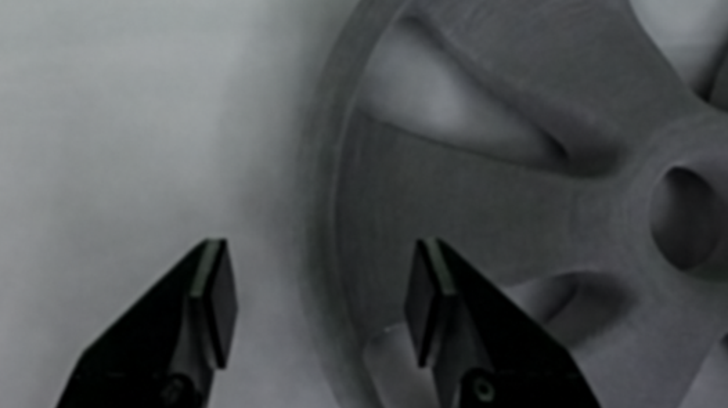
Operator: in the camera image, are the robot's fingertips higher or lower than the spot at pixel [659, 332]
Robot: higher
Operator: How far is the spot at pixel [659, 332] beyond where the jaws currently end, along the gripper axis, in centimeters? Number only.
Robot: 0.6
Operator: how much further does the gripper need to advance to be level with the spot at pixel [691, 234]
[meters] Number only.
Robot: 0.060
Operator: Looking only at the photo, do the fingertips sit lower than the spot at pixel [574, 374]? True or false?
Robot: false
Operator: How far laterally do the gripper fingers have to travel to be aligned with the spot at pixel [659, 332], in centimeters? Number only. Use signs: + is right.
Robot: 11.7
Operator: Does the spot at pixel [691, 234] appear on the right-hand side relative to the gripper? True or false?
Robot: true
